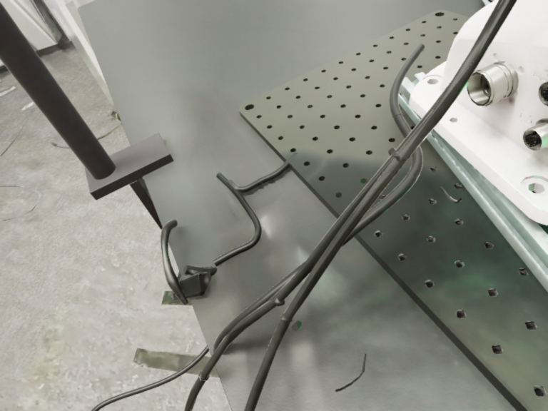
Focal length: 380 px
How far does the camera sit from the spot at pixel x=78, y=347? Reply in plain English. That's 1170 millimetres.
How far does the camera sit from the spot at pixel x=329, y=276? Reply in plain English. That's 276 millimetres.
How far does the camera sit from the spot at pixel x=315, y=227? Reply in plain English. That's 308 millimetres.
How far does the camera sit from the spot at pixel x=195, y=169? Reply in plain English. That's 391 millimetres.
